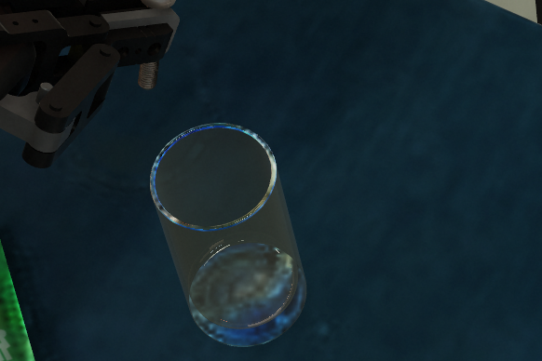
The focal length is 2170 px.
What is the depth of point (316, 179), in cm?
103.2
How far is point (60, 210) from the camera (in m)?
1.05
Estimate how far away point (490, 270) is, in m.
0.98
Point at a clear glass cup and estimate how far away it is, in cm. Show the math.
Location: (231, 218)
Edge pixels: (171, 254), (289, 215)
Size in the image = sqrt((289 - 171)^2 + (254 - 215)^2) = 124 px
True size ≈ 5.4 cm
Distance = focal length * true size / size in the image = 2170 * 5.4 / 124 = 94.5 cm
